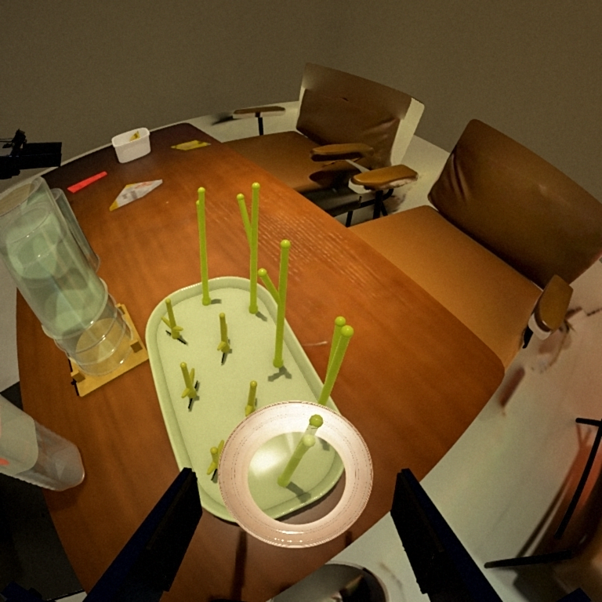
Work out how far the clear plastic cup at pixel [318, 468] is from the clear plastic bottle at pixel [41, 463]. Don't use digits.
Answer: Two hundred fifty-five millimetres
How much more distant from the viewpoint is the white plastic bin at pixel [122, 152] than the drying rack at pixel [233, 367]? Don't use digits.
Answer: Three hundred sixty-six millimetres
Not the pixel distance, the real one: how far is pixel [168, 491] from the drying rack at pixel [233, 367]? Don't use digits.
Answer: Two hundred thirty-six millimetres
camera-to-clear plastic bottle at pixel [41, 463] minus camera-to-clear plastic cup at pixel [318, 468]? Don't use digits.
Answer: Fifty-four millimetres
